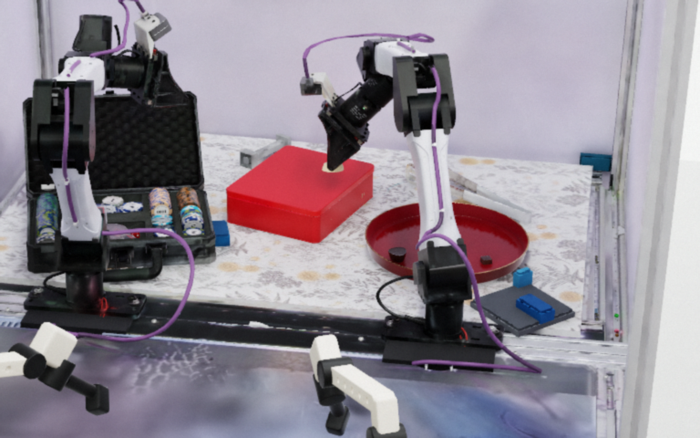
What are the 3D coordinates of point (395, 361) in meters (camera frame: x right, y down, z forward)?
(0.073, 0.231, 2.703)

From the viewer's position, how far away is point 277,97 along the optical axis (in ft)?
11.473

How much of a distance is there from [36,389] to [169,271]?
17.40 inches

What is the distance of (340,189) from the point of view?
315.1cm

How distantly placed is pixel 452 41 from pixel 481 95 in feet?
0.426

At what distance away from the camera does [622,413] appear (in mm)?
2447

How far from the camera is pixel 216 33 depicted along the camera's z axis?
11.332ft

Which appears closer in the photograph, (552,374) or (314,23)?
(552,374)

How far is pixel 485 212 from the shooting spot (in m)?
3.183

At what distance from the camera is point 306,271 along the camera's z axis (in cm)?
299.4

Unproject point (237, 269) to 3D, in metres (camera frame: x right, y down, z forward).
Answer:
(-0.201, 0.091, 2.994)

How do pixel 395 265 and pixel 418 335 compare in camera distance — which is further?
pixel 395 265

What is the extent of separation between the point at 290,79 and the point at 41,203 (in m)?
0.657

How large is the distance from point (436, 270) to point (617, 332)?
407mm

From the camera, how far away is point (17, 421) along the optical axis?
8.292ft

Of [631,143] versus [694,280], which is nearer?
[631,143]

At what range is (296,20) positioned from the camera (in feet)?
11.215
